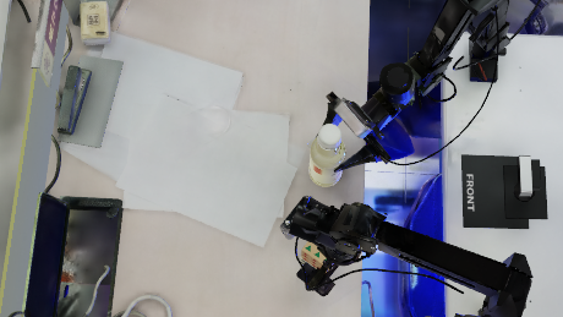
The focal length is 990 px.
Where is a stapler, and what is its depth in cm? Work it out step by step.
Location: (72, 108)
Opposite edges: (64, 134), (80, 68)
Span in pixels = sqrt((80 - 64)^2 + (134 - 68)^2) = 68 px
Real span: about 12.9 cm
Distance from the camera = focal length * real span / span in pixels = 990 * 12.9 / 68 = 187.8 cm
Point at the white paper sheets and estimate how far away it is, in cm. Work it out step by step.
Location: (179, 130)
Opposite edges: (109, 115), (294, 175)
Span in pixels = sqrt((294 - 109)^2 + (175 - 115)^2) = 194 px
Real span: about 37.1 cm
Distance from the camera = focal length * real span / span in pixels = 990 * 37.1 / 194 = 189.3 cm
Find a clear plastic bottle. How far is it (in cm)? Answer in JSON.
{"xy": [321, 175], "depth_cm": 183.8}
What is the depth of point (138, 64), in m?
1.93
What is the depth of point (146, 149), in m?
1.89
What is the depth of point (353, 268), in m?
1.87
